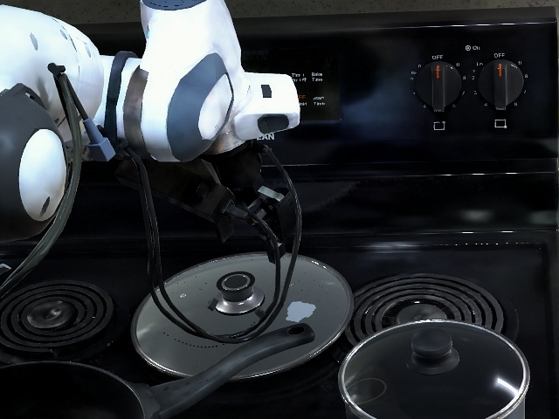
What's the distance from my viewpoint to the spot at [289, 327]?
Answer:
Approx. 1.90 metres.
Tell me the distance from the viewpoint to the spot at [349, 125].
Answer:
Approx. 2.13 metres.
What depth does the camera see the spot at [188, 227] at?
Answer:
Approx. 2.24 metres.
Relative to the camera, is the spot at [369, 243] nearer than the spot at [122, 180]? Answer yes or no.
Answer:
No.
